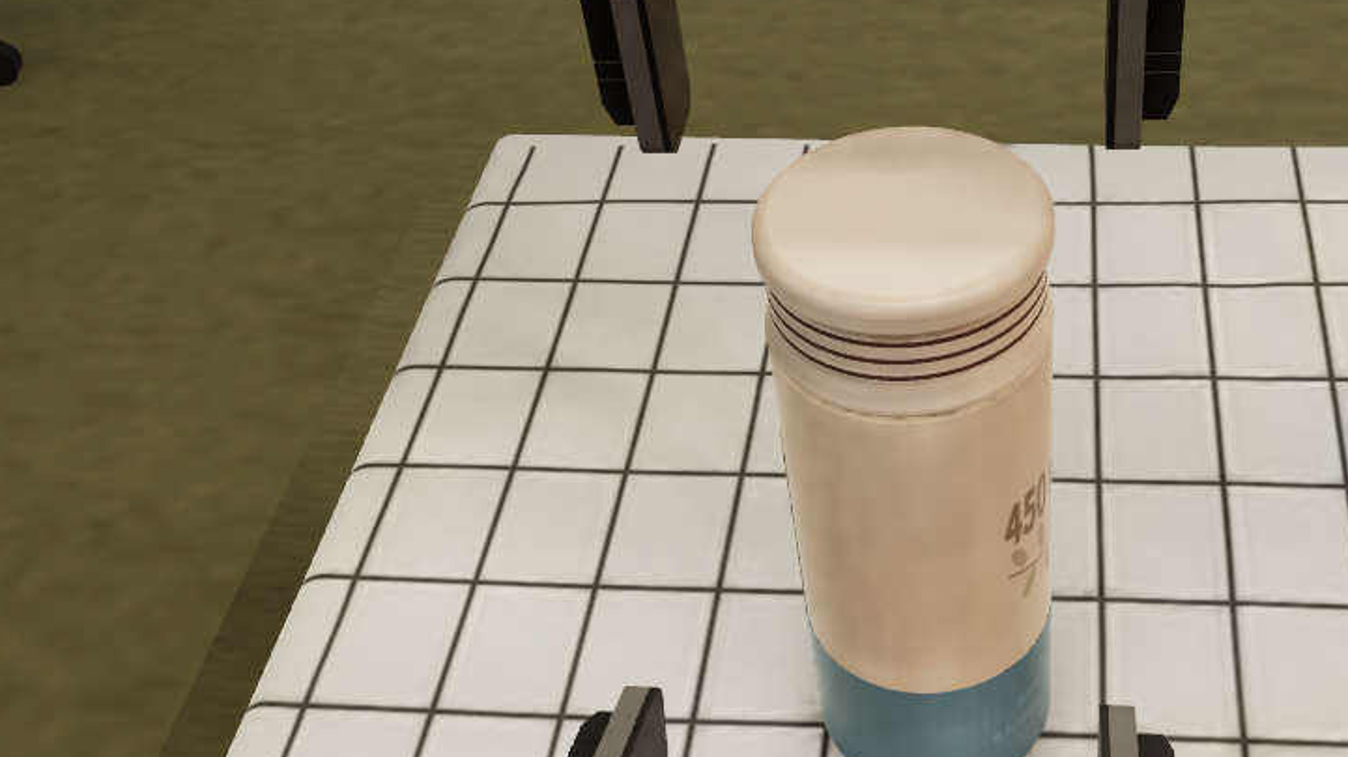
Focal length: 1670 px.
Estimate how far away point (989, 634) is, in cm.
40.6
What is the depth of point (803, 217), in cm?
35.3
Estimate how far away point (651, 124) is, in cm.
32.9
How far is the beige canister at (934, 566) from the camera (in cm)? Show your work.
Actual span ≈ 6.1 cm
Opposite edges: (802, 577), (1050, 558)
Span in pixels = sqrt((1050 - 802)^2 + (577 - 558)^2) = 249 px
Distance from the camera = focal length * actual span / span in pixels = 1670 * 6.1 / 249 = 40.9 cm
